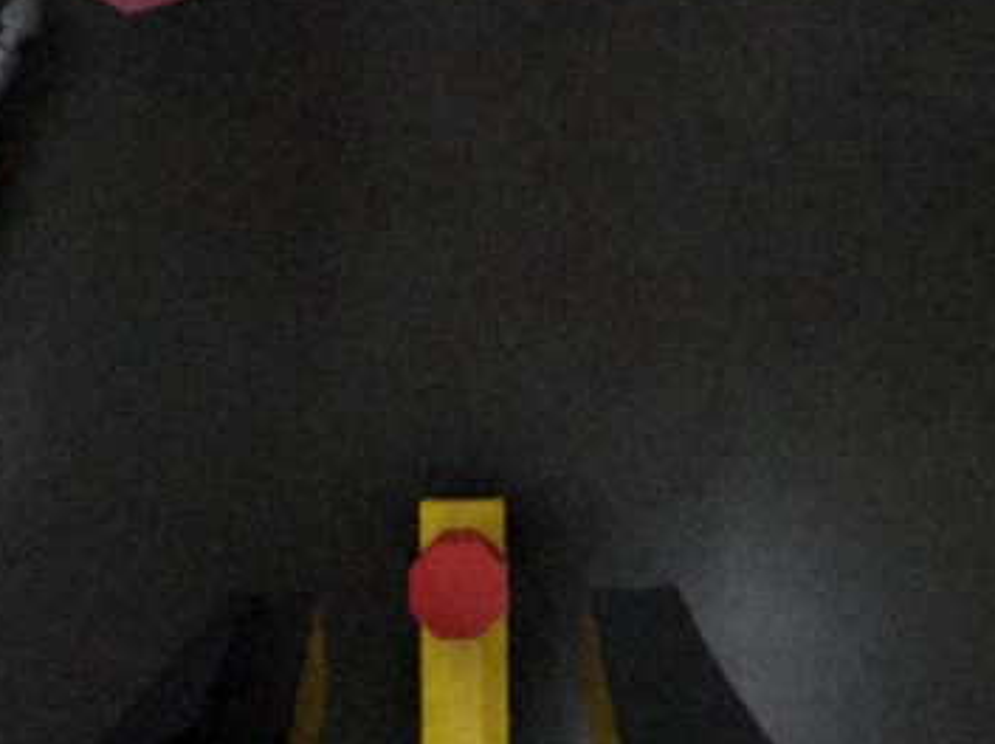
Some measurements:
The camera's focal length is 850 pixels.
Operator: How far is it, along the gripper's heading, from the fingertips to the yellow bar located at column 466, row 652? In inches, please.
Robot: 1
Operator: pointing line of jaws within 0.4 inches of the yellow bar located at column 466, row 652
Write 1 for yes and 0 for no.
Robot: 0
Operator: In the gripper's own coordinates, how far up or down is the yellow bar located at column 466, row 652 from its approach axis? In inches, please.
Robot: down 1
